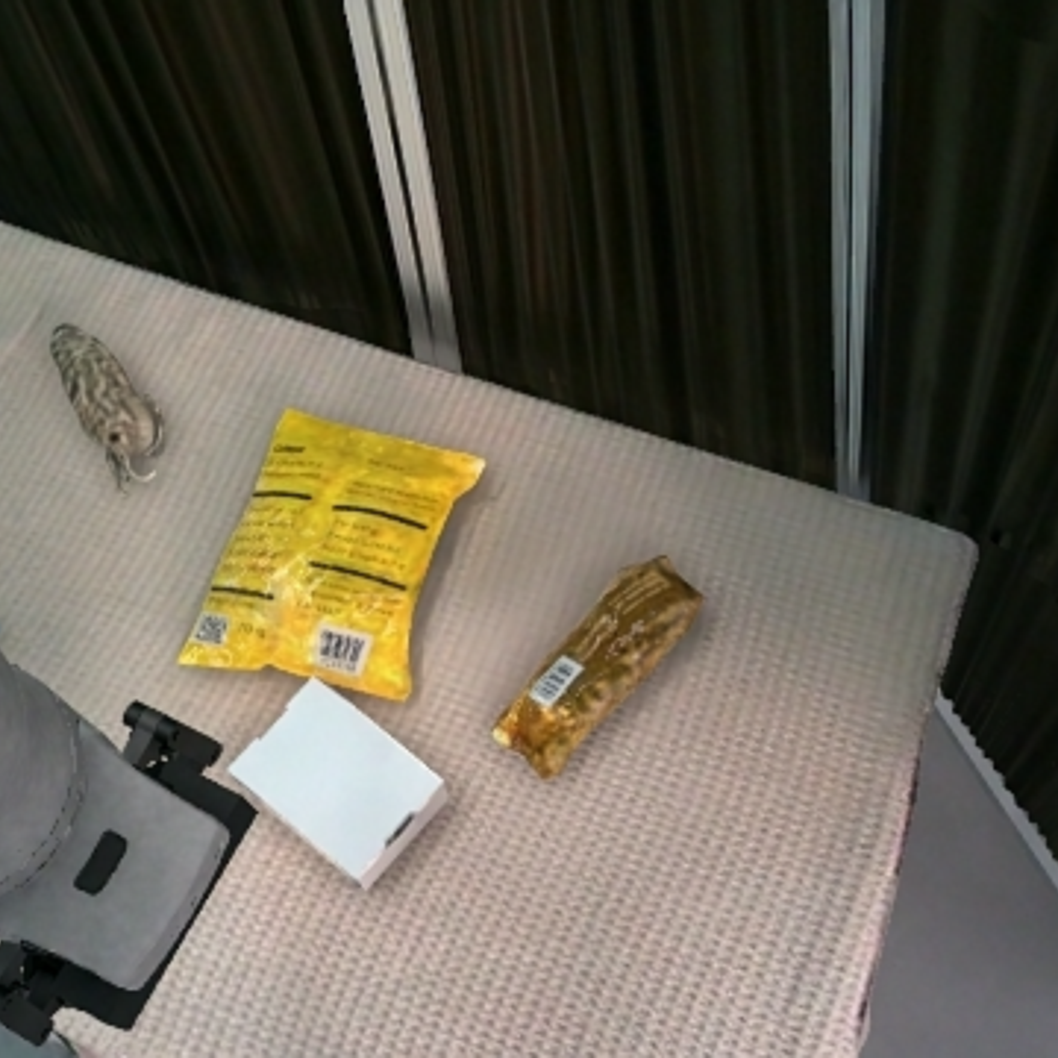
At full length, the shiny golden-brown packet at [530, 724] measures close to 183 mm.
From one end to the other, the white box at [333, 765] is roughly 130 mm.
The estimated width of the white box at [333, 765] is 92 mm.
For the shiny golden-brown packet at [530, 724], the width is 62 mm.
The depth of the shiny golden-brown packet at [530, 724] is 963 mm.
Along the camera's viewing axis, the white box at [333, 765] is 952 mm out.
